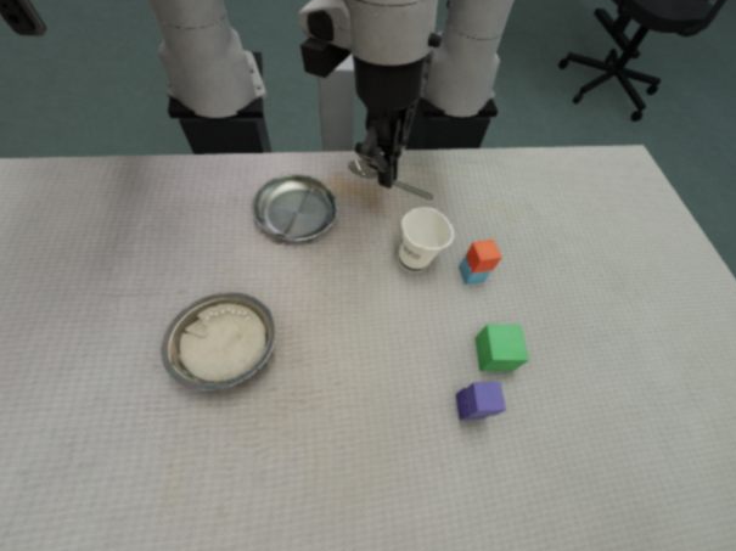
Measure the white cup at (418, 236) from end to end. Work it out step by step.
Real size ~ 9.8 cm
Opposite edges: (397, 258), (442, 214)
Apparent size = sqrt((442 - 397)**2 + (258 - 214)**2) = 63 px
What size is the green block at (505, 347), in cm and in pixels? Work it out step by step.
Real size ~ 6.8 cm
Opposite edges: (476, 347), (526, 347)
Apparent size = 526 - 476 = 50 px
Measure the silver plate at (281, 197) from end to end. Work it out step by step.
Real size ~ 14.0 cm
Opposite edges: (252, 207), (337, 207)
Apparent size = 337 - 252 = 85 px
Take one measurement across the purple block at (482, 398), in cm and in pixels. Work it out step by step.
Real size ~ 4.5 cm
Opposite edges: (466, 398), (503, 398)
Apparent size = 503 - 466 = 37 px
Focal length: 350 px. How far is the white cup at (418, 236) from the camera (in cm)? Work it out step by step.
Distance from the camera = focal length * real size / apparent size = 350 * 9.8 / 63 = 54.4 cm
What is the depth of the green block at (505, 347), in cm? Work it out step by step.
Distance from the camera = focal length * real size / apparent size = 350 * 6.8 / 50 = 47.6 cm
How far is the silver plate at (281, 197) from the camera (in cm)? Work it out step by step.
Distance from the camera = focal length * real size / apparent size = 350 * 14.0 / 85 = 57.6 cm
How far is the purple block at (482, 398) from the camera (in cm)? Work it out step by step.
Distance from the camera = focal length * real size / apparent size = 350 * 4.5 / 37 = 42.6 cm
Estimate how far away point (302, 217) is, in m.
0.592
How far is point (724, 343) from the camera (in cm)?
57.4
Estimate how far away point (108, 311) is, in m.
0.482
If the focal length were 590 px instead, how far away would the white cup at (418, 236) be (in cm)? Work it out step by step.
Distance from the camera = focal length * real size / apparent size = 590 * 9.8 / 63 = 91.8 cm
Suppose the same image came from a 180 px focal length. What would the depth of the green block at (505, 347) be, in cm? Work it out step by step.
Distance from the camera = focal length * real size / apparent size = 180 * 6.8 / 50 = 24.5 cm
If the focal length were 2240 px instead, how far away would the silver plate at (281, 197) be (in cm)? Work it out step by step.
Distance from the camera = focal length * real size / apparent size = 2240 * 14.0 / 85 = 368.9 cm
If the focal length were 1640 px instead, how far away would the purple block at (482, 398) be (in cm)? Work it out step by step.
Distance from the camera = focal length * real size / apparent size = 1640 * 4.5 / 37 = 199.5 cm
